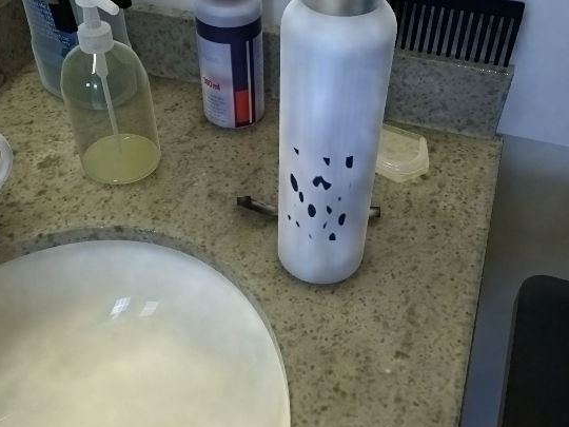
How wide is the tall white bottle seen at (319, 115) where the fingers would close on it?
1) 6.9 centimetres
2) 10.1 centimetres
1
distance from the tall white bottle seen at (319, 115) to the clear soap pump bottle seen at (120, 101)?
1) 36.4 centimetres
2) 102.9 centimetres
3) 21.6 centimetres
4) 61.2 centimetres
3
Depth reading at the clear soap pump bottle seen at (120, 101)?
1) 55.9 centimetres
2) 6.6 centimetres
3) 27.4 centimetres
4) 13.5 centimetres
1
